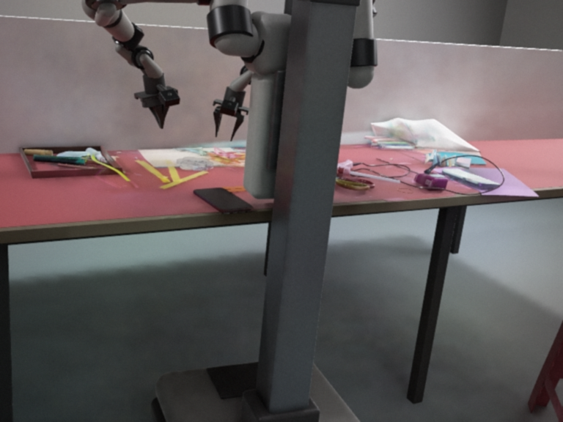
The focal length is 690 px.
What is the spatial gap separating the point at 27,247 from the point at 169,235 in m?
0.673

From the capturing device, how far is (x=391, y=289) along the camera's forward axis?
10.124ft

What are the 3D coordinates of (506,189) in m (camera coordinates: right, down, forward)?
(0.654, -0.063, 2.023)

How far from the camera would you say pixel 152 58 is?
177.5cm

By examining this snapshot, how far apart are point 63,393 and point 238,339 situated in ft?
2.169

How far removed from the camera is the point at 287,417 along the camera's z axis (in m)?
1.628

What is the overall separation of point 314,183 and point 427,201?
50.1 centimetres

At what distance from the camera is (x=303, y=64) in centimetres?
137.9

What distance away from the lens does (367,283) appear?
3.123 metres

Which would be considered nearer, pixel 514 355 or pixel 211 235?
pixel 514 355

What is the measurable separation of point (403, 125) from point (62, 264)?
1.579 metres

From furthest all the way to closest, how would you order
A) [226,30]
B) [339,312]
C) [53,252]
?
[53,252] > [339,312] > [226,30]

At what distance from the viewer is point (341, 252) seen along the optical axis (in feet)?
11.352

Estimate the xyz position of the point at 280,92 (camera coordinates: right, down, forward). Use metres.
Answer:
(-0.002, -0.256, 1.501)

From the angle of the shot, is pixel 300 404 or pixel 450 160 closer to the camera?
pixel 300 404

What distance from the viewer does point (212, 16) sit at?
57.21 inches

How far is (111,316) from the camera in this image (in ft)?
8.525

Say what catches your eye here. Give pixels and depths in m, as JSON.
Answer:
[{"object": "pale card", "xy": [156, 154], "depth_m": 2.008}, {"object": "scissors", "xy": [358, 184], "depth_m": 1.865}, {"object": "black phone", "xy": [215, 196], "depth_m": 1.656}, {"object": "pink hot glue gun", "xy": [347, 166], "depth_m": 1.987}]
